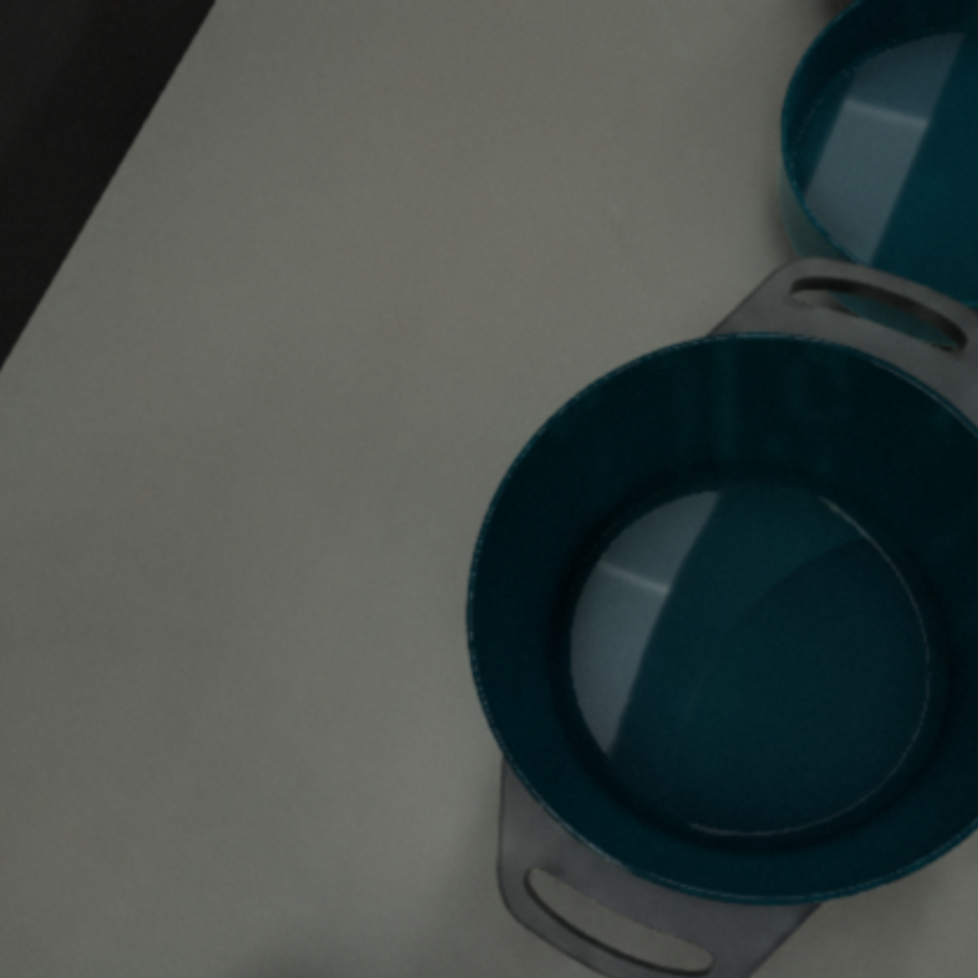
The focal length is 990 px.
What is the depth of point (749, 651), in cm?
26.9
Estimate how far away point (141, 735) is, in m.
0.291
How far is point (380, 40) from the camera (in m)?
0.346
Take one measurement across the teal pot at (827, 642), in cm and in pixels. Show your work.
Physical size ~ 11.5 cm
Edge pixels: (593, 381), (913, 872)
Size in the image = sqrt((913 - 593)**2 + (872 - 381)**2) = 586 px
